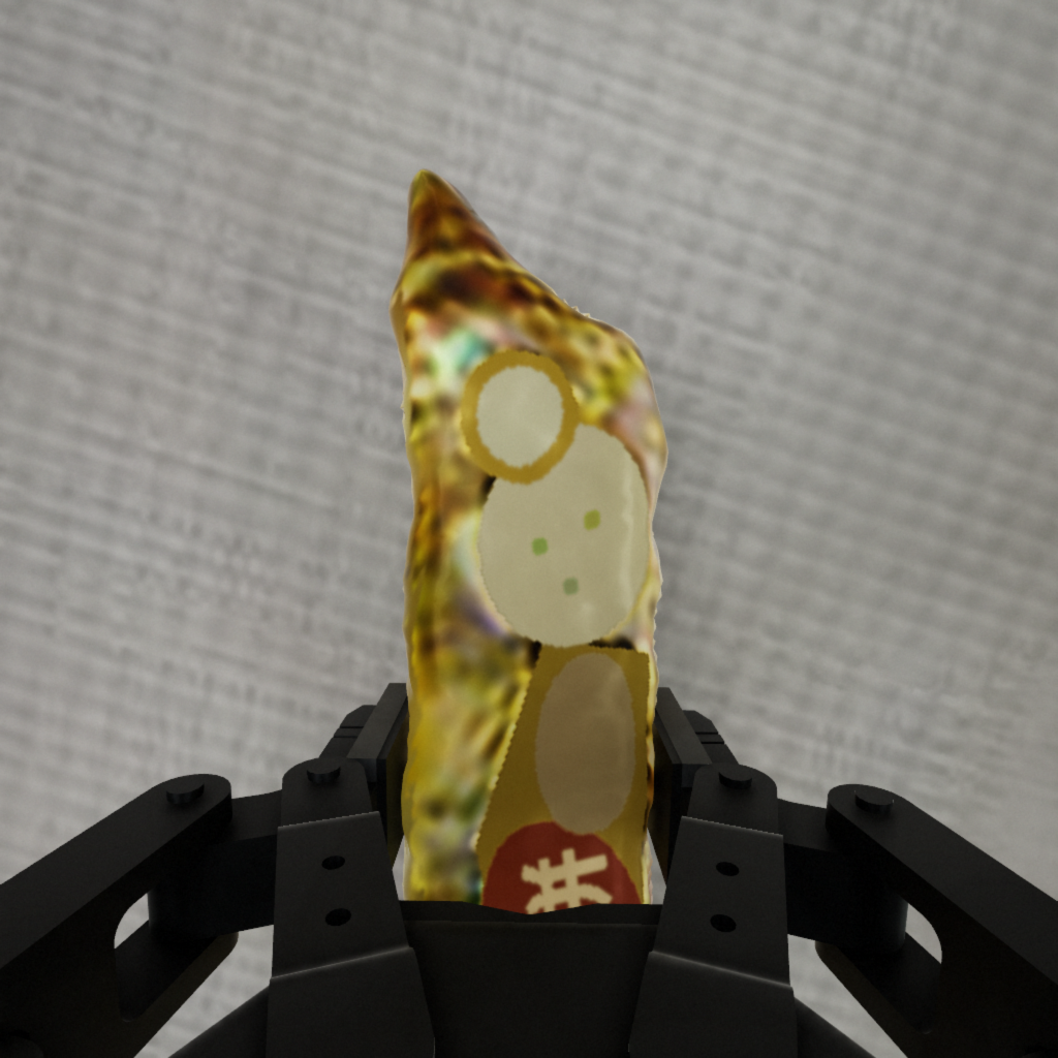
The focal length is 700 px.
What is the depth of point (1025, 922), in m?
0.077
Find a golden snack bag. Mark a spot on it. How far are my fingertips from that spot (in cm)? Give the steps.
Where the fingertips would meet: pixel (528, 736), depth ≈ 14.7 cm
Golden snack bag: pixel (566, 422), depth ≈ 11.3 cm
Forward = object depth − fingertip depth = 11.3 − 14.7 = -3.4 cm
Right of the fingertips ≈ 0.6 cm
Down from the fingertips ≈ -6.1 cm
Total distance = √(forward² + right² + down²) = √((-3.4)² + 0.6² + (-6.1)²) = 7.0 cm
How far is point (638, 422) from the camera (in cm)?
11.5
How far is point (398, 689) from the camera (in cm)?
14.3
